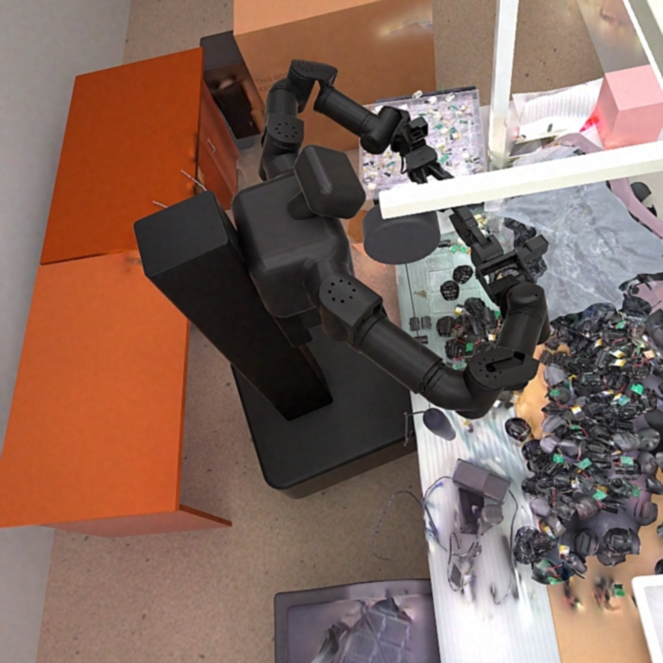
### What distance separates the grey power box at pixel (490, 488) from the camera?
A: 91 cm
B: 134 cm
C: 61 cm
B

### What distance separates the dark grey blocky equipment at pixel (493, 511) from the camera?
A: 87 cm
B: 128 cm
B

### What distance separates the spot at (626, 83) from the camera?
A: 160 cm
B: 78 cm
A

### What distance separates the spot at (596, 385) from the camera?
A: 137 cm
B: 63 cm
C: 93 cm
A

